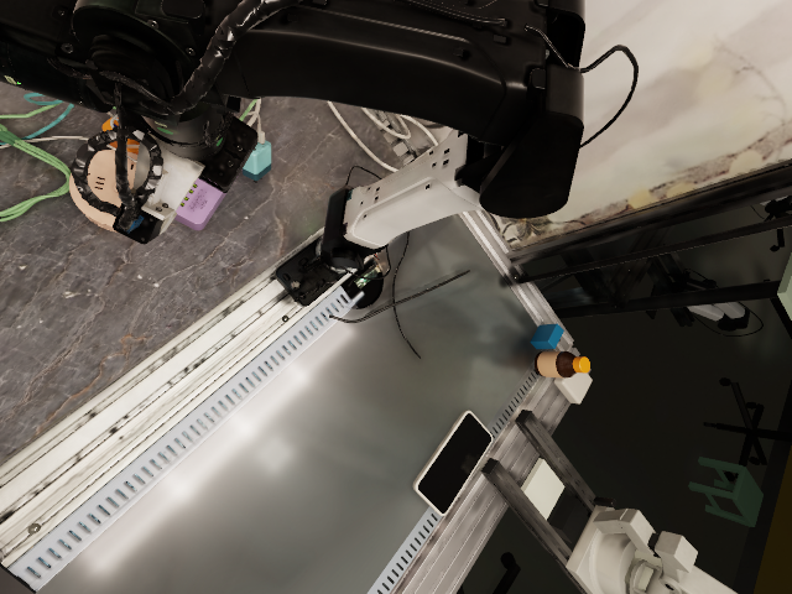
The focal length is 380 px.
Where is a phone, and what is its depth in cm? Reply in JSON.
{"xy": [437, 493], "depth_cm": 62.6}
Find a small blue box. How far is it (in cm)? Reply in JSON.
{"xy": [542, 338], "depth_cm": 75.6}
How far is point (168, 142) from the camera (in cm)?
30.8
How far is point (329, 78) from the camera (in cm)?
21.6
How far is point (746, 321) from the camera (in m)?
1.04
